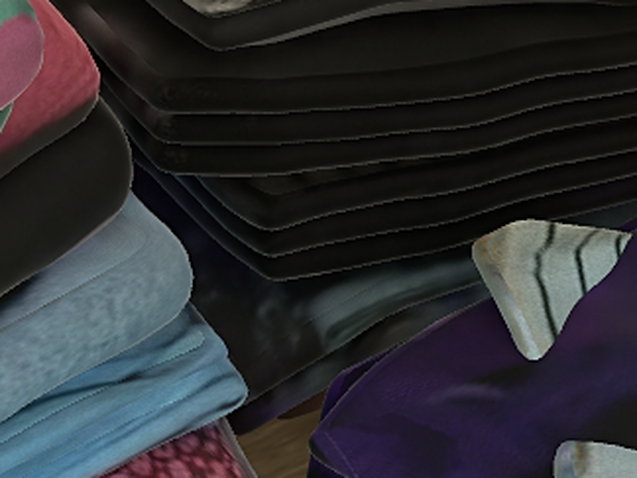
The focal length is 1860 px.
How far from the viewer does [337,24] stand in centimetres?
86.4

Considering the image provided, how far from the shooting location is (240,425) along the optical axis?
0.89 metres

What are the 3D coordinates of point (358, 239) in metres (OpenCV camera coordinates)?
(0.019, 0.000, 0.880)

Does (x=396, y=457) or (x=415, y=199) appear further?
(x=415, y=199)

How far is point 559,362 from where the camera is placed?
30.71 inches

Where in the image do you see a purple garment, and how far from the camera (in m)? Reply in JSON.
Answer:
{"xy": [423, 425], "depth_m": 0.788}

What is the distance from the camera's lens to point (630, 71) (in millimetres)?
883

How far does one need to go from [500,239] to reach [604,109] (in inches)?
3.62

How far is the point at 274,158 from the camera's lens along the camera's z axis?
0.84 metres

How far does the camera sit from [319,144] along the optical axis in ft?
2.76

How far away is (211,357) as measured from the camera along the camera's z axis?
0.84 metres

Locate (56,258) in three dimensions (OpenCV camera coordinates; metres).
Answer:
(-0.112, 0.009, 0.805)

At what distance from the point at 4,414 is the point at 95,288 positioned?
65 mm

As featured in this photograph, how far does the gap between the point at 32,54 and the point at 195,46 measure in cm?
16.4

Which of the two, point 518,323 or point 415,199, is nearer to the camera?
point 518,323

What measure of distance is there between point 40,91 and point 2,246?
0.07 metres

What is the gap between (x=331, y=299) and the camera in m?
0.90
